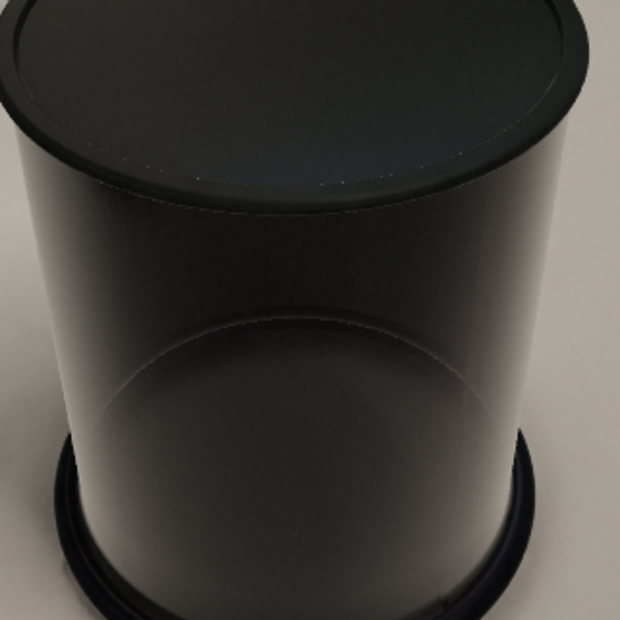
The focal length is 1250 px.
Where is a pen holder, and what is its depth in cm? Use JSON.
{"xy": [331, 265], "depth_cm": 15.4}
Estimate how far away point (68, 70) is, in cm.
16.9
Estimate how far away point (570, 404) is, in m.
0.258
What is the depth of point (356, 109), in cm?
16.1
